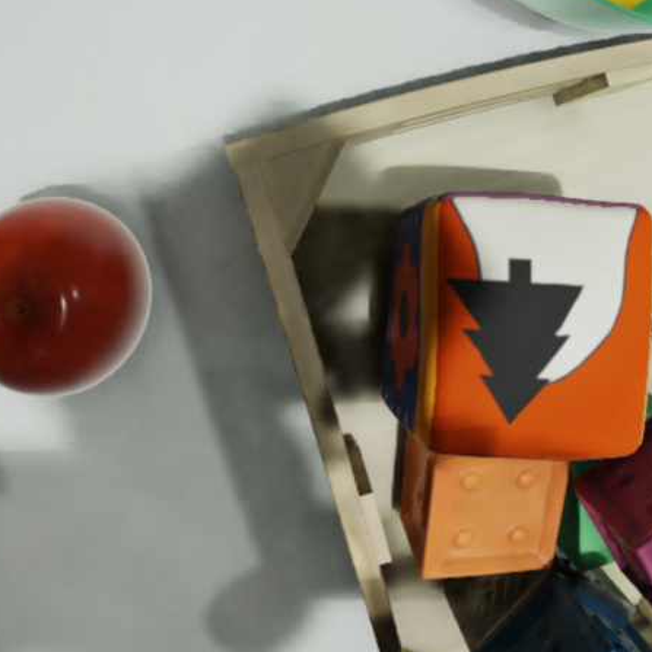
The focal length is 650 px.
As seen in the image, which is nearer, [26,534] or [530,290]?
[530,290]

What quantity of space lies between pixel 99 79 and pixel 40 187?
0.05 m

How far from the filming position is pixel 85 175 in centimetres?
25.1

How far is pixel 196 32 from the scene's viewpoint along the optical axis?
24.4 cm

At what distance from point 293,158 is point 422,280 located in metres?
0.06

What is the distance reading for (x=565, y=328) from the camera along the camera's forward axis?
0.18 m

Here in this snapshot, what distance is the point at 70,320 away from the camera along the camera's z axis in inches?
7.66

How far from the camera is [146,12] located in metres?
0.24

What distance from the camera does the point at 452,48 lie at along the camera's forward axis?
0.25 metres

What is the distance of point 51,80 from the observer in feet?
0.80

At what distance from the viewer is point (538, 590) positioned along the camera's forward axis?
231 mm

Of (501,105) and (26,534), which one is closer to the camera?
(501,105)

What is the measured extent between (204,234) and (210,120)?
0.154ft

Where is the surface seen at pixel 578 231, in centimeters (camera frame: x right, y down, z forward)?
(7.6, -2.8, 18.3)

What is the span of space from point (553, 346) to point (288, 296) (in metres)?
0.09

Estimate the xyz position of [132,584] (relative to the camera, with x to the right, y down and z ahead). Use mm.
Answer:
(-91, 125, 283)

